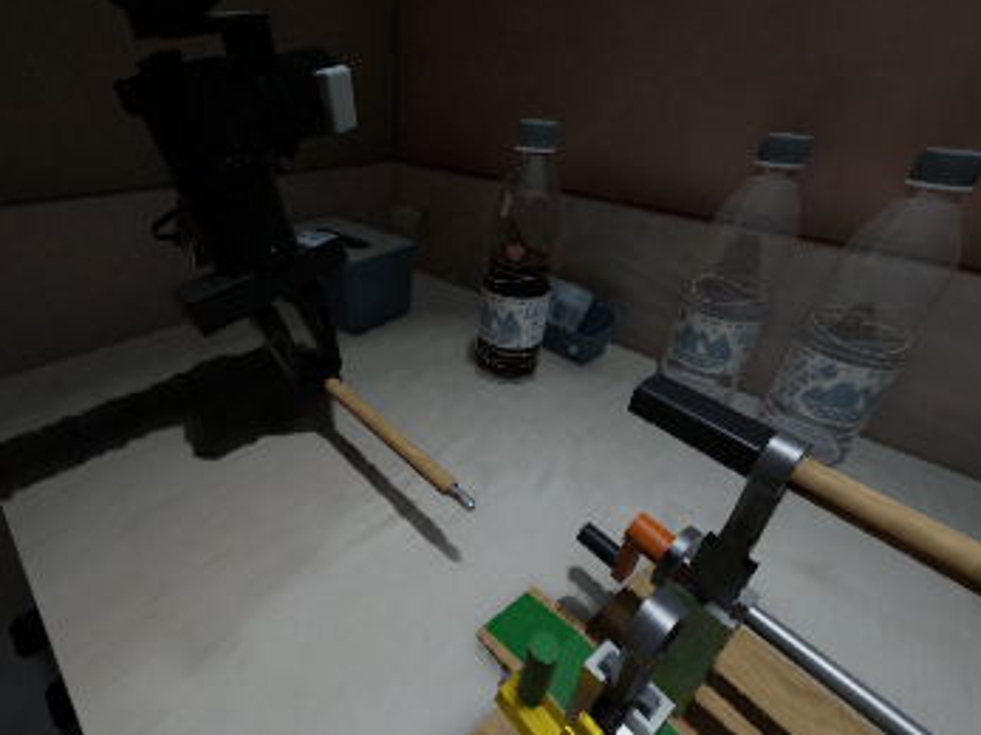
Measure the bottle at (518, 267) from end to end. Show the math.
Real span ≈ 20.8 cm
Edges: (502, 381), (536, 147)
Span in pixels = √((536 - 502)² + (381 - 147)²) = 236 px
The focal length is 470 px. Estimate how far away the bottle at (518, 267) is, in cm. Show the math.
Distance from the camera = focal length × real span / span in pixels = 470 × 20.8 / 236 = 41.4 cm
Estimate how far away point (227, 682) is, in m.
0.23
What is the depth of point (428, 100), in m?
0.63
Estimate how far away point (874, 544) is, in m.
0.31
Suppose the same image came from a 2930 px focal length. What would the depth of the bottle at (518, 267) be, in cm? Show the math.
Distance from the camera = focal length × real span / span in pixels = 2930 × 20.8 / 236 = 258.2 cm
